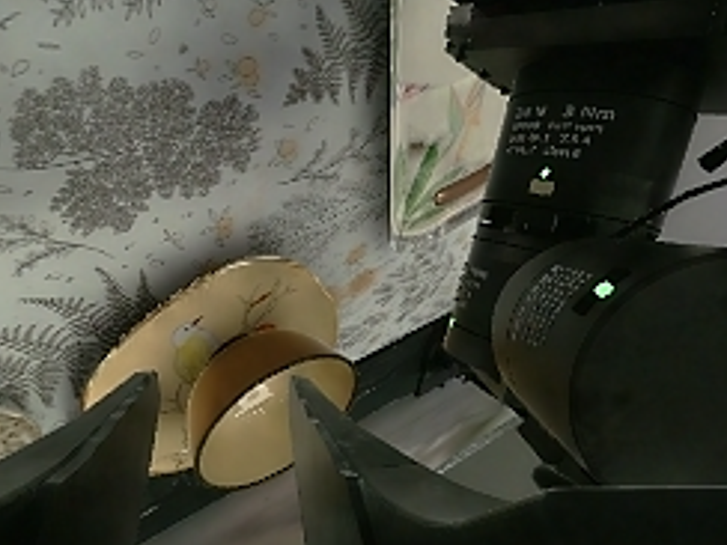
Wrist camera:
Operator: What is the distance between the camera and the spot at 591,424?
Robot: ~11.2 centimeters
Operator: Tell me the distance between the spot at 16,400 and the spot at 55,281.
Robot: ~9.3 centimeters
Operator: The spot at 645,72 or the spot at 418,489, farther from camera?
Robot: the spot at 645,72
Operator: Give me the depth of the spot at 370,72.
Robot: ~32.6 centimeters
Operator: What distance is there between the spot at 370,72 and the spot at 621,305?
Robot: ~25.5 centimeters
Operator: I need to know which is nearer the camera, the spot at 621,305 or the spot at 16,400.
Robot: the spot at 621,305
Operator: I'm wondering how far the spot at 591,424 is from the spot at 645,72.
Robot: ~11.1 centimeters
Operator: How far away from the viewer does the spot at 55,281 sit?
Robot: ~26.4 centimeters
